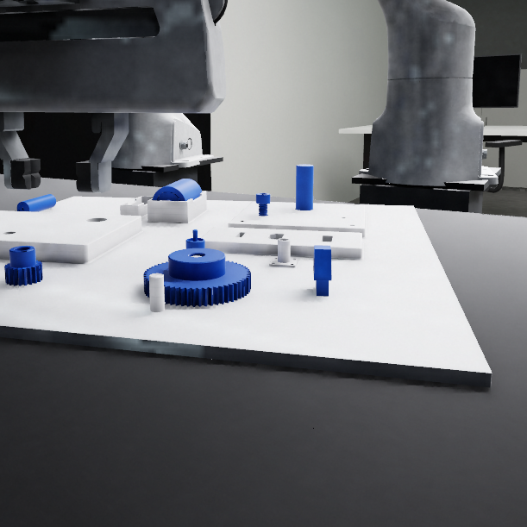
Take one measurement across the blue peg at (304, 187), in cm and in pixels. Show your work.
Actual span ≈ 4.2 cm
Edges: (304, 164), (304, 210)
Apparent span = 210 - 164 = 46 px
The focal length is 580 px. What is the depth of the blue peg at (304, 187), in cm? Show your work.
Distance from the camera = focal length * actual span / apparent span = 580 * 4.2 / 46 = 53.0 cm
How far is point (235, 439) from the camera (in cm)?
19.8
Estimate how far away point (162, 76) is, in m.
0.304
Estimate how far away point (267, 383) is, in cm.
23.7
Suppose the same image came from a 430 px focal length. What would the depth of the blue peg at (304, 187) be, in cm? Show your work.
Distance from the camera = focal length * actual span / apparent span = 430 * 4.2 / 46 = 39.3 cm
